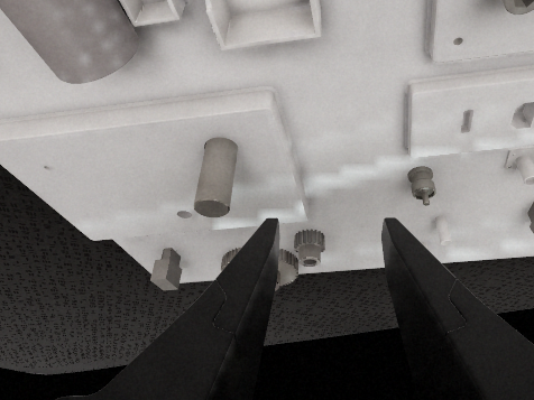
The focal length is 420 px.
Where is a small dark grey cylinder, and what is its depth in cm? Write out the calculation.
Location: (421, 186)
Edges: (418, 167), (428, 204)
Apparent size = sqrt((428 - 418)^2 + (204 - 167)^2) = 38 px
True size ≈ 2.3 cm
Distance = focal length * true size / apparent size = 420 * 2.3 / 38 = 25.4 cm
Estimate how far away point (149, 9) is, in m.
0.16
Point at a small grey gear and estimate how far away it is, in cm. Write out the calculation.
Location: (311, 245)
Edges: (309, 230), (309, 266)
Apparent size = 266 - 230 = 36 px
True size ≈ 2.6 cm
Distance = focal length * true size / apparent size = 420 * 2.6 / 36 = 30.3 cm
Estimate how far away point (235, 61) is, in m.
0.19
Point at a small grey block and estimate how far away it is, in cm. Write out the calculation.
Location: (165, 272)
Edges: (163, 290), (171, 247)
Apparent size = sqrt((171 - 163)^2 + (290 - 247)^2) = 44 px
True size ≈ 3.2 cm
Distance = focal length * true size / apparent size = 420 * 3.2 / 44 = 30.5 cm
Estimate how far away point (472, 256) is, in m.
0.34
